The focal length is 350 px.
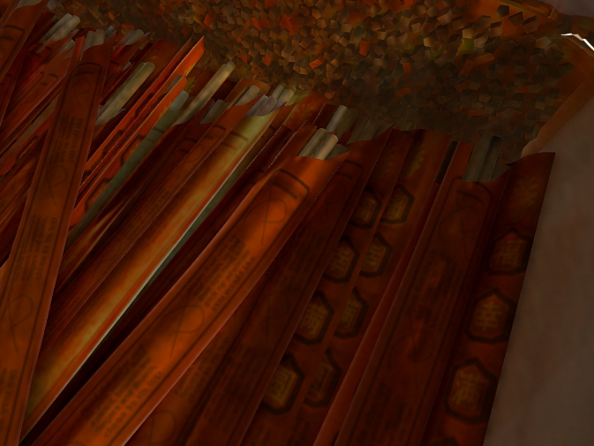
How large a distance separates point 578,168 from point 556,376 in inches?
2.83

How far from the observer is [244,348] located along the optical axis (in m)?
0.130

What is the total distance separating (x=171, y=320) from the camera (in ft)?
0.429

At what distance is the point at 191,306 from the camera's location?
132mm

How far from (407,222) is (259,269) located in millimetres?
65

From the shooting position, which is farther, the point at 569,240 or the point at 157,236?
the point at 157,236

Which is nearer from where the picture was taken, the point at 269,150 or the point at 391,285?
the point at 391,285

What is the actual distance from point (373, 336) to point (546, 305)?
54 millimetres

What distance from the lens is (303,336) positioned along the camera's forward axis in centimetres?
13.1

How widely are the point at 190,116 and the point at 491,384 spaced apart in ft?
0.554

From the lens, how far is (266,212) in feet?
0.480

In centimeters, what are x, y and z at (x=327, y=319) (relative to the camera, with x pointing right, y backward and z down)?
(1.2, -13.5, 3.7)

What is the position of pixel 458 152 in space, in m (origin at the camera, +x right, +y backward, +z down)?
(0.070, -0.154, -0.031)

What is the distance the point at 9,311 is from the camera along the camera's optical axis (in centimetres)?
12.4

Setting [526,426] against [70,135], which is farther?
[70,135]

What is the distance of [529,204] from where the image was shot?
13.7 centimetres

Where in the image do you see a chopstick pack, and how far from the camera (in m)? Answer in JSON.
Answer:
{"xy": [479, 180], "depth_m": 0.149}

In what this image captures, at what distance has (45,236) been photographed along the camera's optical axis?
0.136 meters
